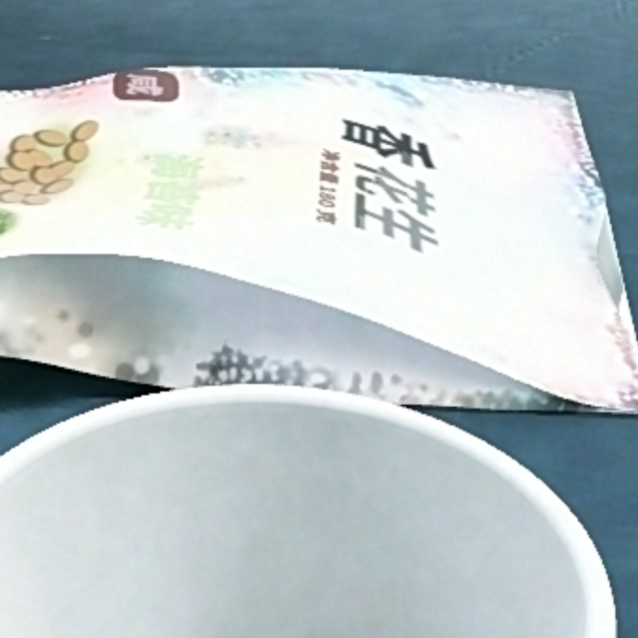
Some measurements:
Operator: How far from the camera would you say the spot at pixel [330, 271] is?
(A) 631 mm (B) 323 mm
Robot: (B) 323 mm
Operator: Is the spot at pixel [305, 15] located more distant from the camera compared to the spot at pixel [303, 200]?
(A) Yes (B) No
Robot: (A) Yes
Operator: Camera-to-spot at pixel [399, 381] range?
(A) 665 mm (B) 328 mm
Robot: (B) 328 mm
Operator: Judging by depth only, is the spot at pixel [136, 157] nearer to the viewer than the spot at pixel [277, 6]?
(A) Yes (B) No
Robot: (A) Yes
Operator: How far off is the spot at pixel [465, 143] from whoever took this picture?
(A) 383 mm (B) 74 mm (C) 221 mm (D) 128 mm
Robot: (A) 383 mm
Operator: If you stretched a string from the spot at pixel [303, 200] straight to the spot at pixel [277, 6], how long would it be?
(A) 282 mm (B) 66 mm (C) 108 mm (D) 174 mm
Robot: (A) 282 mm
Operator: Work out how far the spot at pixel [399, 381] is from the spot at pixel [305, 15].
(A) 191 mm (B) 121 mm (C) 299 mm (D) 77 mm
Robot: (C) 299 mm
